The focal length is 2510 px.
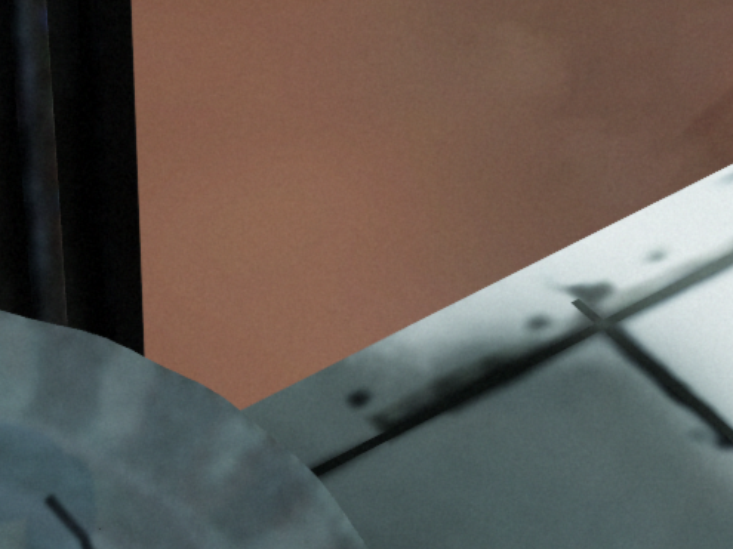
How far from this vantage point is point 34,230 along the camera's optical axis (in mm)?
1004

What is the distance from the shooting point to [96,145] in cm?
100.2

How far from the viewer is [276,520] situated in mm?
512

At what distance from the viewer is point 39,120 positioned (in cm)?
96.6

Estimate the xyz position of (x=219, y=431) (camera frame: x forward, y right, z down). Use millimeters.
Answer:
(528, -31, 33)

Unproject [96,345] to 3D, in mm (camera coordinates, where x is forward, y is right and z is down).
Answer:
(544, -58, 15)

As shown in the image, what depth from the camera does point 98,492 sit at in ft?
1.722

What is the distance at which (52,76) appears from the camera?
97.7 cm

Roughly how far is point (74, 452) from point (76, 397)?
1.3 centimetres

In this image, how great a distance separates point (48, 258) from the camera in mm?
1014

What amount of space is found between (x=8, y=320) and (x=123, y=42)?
43.2 centimetres

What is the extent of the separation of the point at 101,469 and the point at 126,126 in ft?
1.585

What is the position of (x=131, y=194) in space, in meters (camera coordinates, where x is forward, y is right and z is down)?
(1.022, -0.096, -0.033)

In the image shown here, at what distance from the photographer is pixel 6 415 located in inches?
21.07

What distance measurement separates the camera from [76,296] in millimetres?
1061

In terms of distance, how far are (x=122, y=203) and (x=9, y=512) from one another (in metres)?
0.502

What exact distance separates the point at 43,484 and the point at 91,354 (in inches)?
1.25
